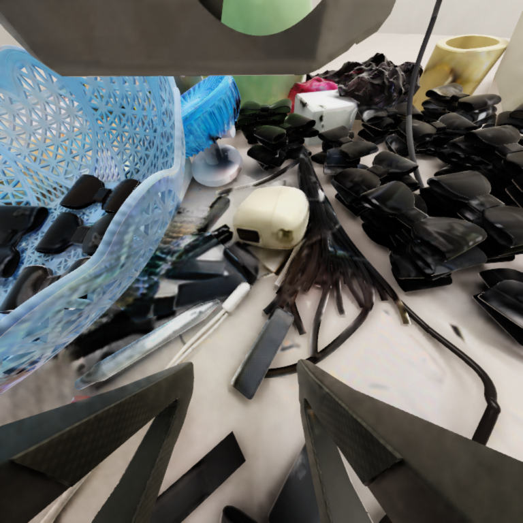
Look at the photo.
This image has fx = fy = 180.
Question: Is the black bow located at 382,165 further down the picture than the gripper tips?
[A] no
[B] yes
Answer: [A] no

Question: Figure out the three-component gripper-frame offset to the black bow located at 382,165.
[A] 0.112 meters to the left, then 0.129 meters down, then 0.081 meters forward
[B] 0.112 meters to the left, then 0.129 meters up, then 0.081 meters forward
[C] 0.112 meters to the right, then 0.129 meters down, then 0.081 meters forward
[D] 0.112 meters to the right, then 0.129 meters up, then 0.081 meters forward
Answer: [D] 0.112 meters to the right, then 0.129 meters up, then 0.081 meters forward

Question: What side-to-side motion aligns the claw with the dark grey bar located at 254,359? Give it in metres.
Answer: 0.003 meters to the right

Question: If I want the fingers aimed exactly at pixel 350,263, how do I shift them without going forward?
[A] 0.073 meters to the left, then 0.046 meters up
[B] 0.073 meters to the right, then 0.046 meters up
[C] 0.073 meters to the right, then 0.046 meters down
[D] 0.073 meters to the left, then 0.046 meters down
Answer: [B] 0.073 meters to the right, then 0.046 meters up

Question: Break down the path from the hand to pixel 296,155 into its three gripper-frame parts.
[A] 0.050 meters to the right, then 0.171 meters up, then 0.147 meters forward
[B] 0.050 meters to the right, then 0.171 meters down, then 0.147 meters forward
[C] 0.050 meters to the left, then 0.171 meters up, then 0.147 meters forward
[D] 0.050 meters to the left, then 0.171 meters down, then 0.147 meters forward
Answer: [A] 0.050 meters to the right, then 0.171 meters up, then 0.147 meters forward

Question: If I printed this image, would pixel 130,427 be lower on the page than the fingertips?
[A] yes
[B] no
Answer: [A] yes

